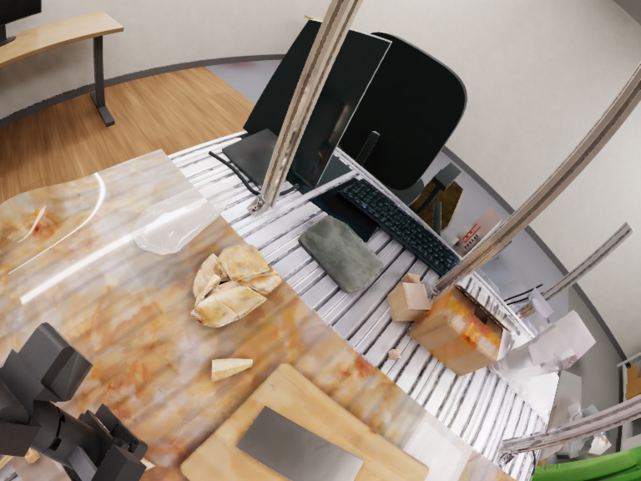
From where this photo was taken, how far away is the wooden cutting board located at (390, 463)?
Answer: 370 millimetres
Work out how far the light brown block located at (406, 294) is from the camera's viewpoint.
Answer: 541 millimetres
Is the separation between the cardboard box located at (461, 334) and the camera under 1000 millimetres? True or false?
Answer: True
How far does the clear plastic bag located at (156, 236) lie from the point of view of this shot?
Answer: 459 millimetres
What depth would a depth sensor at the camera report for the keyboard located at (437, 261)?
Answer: 691 millimetres
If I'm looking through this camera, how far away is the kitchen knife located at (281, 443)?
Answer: 346 millimetres
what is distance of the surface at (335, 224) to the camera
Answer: 653 millimetres
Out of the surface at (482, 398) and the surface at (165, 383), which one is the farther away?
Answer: The surface at (482, 398)
